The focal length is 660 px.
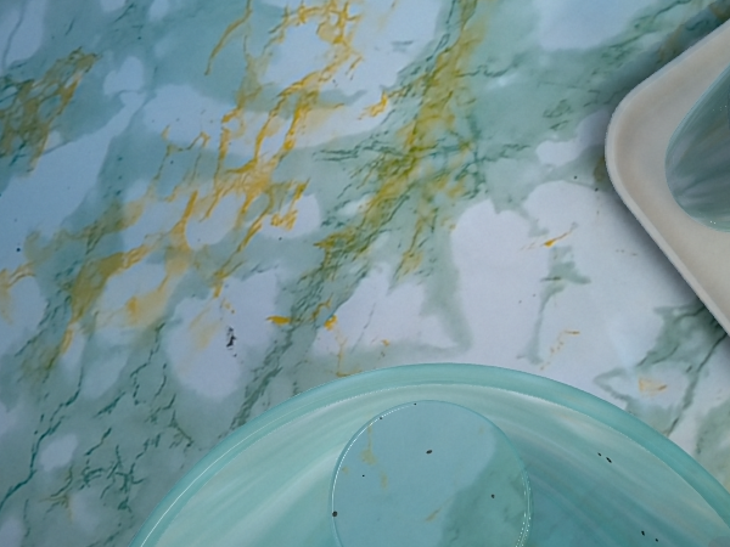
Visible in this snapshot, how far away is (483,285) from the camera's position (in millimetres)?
281

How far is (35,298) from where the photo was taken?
0.958 ft

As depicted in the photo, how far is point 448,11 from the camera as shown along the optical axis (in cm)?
29.0

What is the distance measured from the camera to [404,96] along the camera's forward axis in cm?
28.9

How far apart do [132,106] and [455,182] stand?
148 mm

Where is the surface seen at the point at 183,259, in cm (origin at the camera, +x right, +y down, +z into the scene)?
(-7.8, -0.6, 28.9)

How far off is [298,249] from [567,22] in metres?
0.156

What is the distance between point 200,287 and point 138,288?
0.027 meters

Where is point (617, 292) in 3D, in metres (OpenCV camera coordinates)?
(0.107, 0.008, 0.277)

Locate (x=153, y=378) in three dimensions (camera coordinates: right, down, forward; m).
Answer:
(-0.089, 0.044, 0.286)

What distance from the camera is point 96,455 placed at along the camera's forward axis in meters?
0.285

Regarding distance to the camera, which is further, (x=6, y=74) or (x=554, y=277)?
(x=6, y=74)

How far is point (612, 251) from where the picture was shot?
0.913 feet

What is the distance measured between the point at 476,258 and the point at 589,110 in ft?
0.271

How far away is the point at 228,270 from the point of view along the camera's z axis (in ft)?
0.944

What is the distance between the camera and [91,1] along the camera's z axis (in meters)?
0.301

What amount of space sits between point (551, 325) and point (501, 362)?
27 mm

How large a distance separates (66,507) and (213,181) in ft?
0.489

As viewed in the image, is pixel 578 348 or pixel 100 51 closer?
pixel 578 348

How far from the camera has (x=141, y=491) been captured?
11.15 inches
